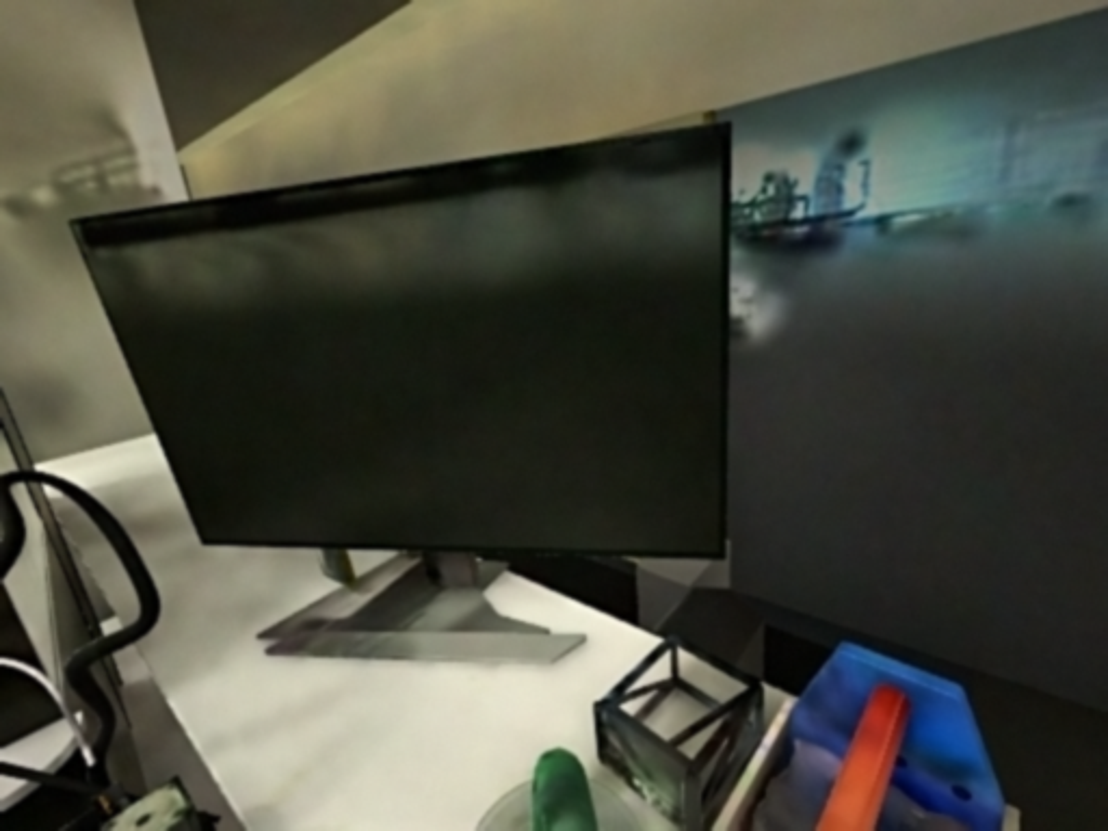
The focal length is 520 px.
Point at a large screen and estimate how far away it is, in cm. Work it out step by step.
Position in the image: (546, 390)
Edges: (398, 168), (471, 661)
Span in the image = √((471 - 398)² + (661 - 168)²) = 498 px
Real span ≈ 45.8 cm
Distance = focal length × real span / span in the image = 520 × 45.8 / 498 = 47.8 cm
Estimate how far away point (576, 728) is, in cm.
42.2
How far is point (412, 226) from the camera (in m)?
0.44
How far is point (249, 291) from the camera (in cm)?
48.9
